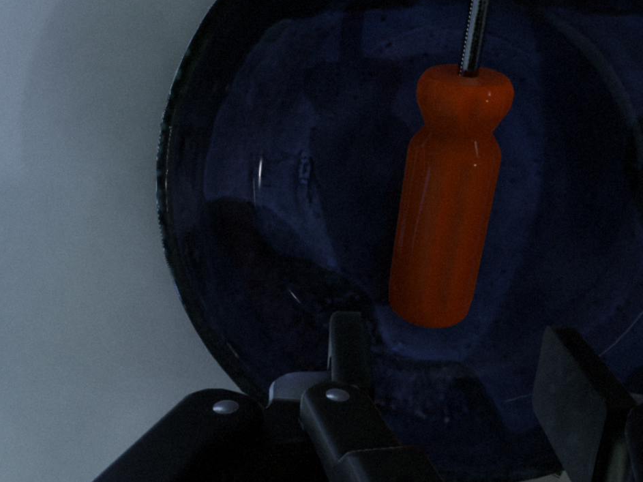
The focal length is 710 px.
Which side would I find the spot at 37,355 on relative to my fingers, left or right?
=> left
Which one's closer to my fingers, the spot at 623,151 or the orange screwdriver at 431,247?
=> the orange screwdriver
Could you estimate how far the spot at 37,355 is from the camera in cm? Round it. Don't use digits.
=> thirty centimetres
